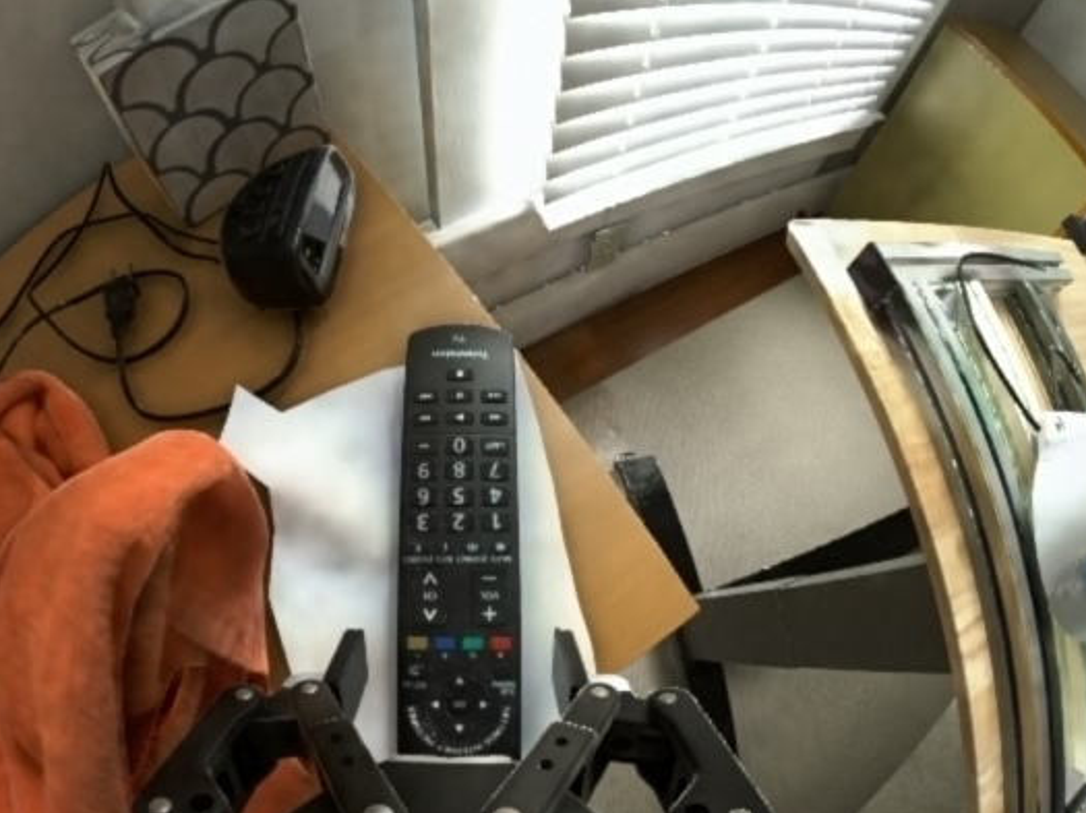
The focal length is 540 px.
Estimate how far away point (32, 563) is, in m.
0.096
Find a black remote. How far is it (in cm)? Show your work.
Position in the image: (470, 489)
Endpoints: (399, 542), (519, 542)
Apparent size = 519 - 399 = 120 px
Actual size ≈ 4.7 cm
Distance = focal length × actual size / apparent size = 540 × 4.7 / 120 = 21.1 cm
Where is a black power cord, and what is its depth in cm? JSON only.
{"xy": [116, 315], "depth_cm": 25.4}
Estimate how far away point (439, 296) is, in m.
0.269
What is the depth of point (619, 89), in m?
0.461
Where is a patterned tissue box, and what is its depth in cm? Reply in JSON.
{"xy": [249, 116], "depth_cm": 24.8}
